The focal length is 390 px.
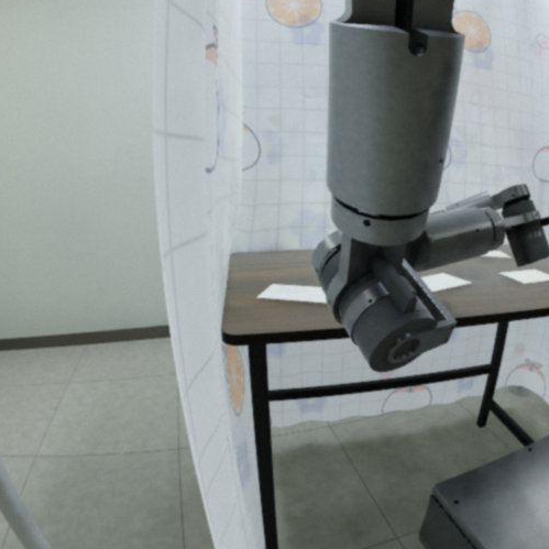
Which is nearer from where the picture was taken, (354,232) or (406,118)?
(406,118)

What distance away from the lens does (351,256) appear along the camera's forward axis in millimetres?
353

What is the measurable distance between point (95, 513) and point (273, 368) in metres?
0.78

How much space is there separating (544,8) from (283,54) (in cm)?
108.0

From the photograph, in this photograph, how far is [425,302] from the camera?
386 mm

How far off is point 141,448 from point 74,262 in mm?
1278

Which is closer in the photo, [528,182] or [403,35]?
[403,35]

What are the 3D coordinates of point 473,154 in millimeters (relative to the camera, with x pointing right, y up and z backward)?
(669, 411, -1162)

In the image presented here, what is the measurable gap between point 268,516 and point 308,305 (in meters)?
0.48

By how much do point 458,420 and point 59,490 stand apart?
5.120 feet

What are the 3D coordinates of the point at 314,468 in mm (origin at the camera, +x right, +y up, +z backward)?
(134, -672, -1237)

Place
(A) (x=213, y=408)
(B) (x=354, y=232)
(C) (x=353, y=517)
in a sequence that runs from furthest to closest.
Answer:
(C) (x=353, y=517)
(B) (x=354, y=232)
(A) (x=213, y=408)

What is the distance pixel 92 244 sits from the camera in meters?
2.13

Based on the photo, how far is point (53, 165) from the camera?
1.96 meters

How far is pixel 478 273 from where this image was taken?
86.5 cm

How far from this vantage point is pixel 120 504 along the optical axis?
1.05 m

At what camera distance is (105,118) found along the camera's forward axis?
1967mm

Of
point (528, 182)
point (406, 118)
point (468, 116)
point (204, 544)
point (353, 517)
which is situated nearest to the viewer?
point (406, 118)

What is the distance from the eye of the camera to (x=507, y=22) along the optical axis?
1.04 meters

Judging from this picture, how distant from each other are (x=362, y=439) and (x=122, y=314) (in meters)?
1.60

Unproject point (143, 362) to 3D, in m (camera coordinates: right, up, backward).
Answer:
(-0.725, -0.481, -2.038)

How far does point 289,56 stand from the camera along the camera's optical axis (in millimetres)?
1031

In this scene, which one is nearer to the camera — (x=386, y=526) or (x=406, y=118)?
(x=406, y=118)
